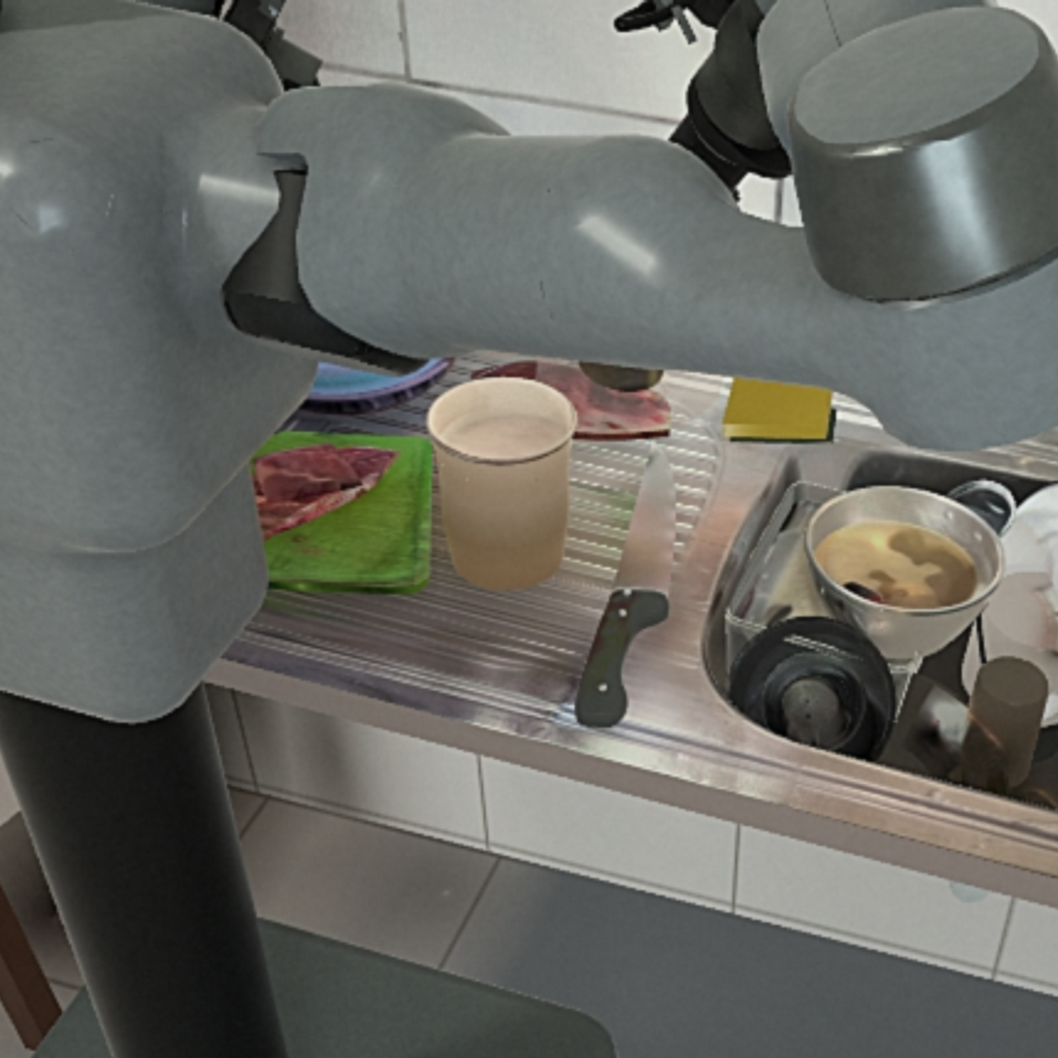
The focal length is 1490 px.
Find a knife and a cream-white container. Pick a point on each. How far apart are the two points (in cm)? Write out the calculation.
Knife: at (652, 519), depth: about 122.9 cm
Cream-white container: at (524, 427), depth: about 114.4 cm
Difference across the image: about 11.4 cm
Depth difference = 122.9 - 114.4 = 8.5 cm
Straight-line distance = sqrt(difference across the image^2 + depth difference^2) = sqrt(11.4^2 + 8.5^2) = 14.2 cm
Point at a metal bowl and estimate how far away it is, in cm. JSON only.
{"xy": [935, 570], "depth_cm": 122.1}
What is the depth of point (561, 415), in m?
1.144
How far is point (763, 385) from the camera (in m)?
1.378
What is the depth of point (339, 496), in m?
1.208
